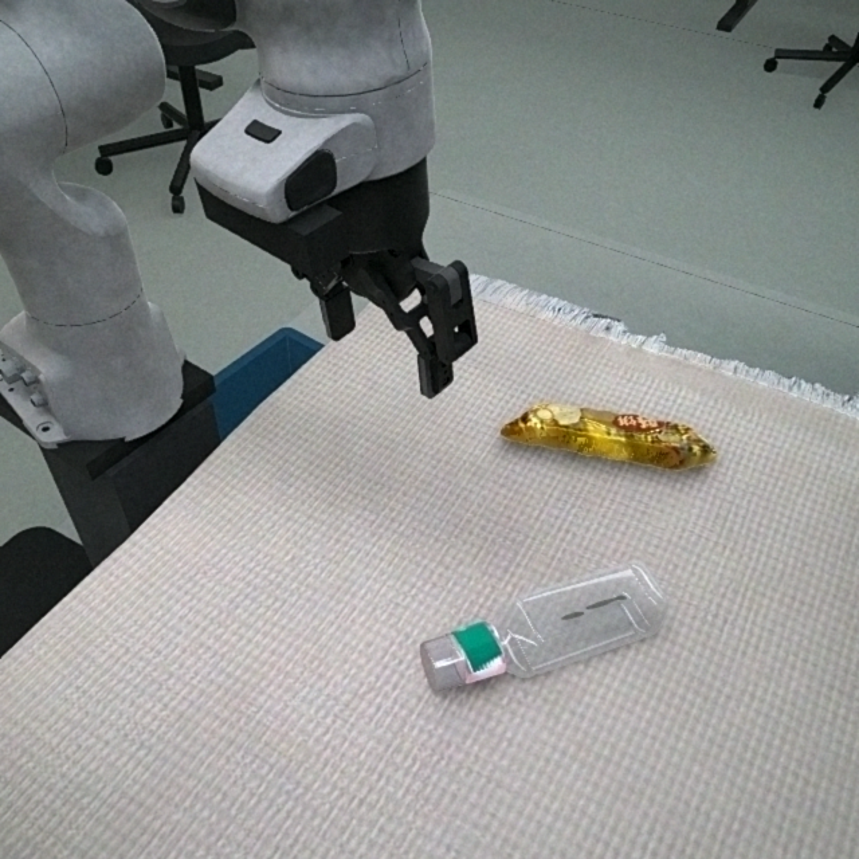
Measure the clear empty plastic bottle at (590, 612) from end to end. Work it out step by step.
Real span ≈ 18.1 cm
Endpoints: (461, 656), (662, 589)
Span in pixels = √((662 − 461)² + (656 − 589)²) = 212 px
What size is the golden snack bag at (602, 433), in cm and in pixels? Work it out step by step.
Real span ≈ 21.1 cm
Endpoints: (515, 419), (716, 453)
Span in pixels = √((716 − 515)² + (453 − 419)²) = 204 px
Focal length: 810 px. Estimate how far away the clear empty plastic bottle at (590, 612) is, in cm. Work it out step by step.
Depth = focal length × real span ÷ span in pixels = 810 × 18.1 ÷ 212 = 69.2 cm
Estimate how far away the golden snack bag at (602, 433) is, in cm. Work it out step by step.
Depth = focal length × real span ÷ span in pixels = 810 × 21.1 ÷ 204 = 83.8 cm
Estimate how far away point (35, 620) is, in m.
1.338
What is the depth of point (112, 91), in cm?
65.5
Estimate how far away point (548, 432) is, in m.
0.856
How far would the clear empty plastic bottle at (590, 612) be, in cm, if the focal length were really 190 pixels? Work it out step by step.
Depth = focal length × real span ÷ span in pixels = 190 × 18.1 ÷ 212 = 16.2 cm
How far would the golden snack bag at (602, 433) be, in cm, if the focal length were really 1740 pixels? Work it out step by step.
Depth = focal length × real span ÷ span in pixels = 1740 × 21.1 ÷ 204 = 180.0 cm
